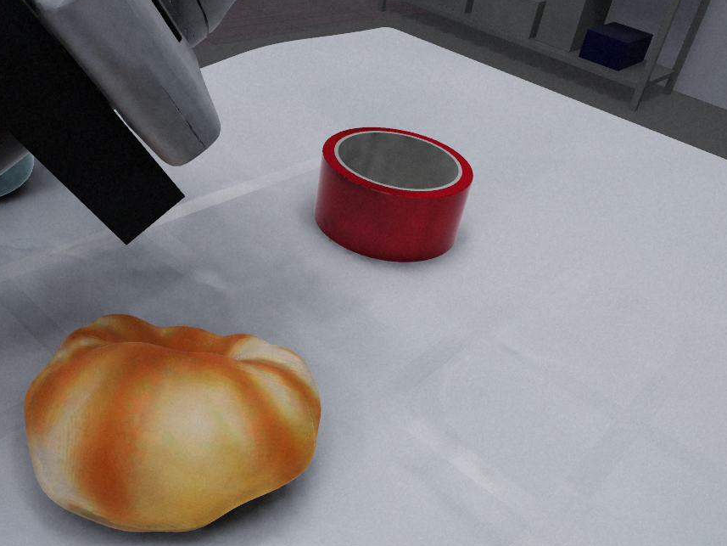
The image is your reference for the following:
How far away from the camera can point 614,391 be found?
0.362m

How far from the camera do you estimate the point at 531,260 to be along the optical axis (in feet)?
1.494

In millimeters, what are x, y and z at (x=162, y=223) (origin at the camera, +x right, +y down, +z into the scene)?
(-120, -29, 420)

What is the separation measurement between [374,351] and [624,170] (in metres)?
0.352

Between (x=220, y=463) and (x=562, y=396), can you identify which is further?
(x=562, y=396)

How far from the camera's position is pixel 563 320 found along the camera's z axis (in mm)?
406

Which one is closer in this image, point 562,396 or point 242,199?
point 562,396

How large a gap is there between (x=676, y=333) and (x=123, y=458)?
32.0cm

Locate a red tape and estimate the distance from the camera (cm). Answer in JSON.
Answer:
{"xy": [369, 184], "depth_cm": 40.6}

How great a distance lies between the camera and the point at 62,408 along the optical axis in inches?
9.54

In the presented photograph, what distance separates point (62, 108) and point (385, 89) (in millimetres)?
505

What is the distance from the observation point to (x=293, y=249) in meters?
0.421

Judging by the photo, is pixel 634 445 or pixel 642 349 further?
pixel 642 349

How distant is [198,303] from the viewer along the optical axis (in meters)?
0.365

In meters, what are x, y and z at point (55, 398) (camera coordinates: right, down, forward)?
(-0.108, 0.044, 0.246)

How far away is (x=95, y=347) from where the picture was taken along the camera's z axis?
0.894 feet

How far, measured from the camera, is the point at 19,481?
0.861 ft

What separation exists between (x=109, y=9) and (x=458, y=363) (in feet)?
0.794
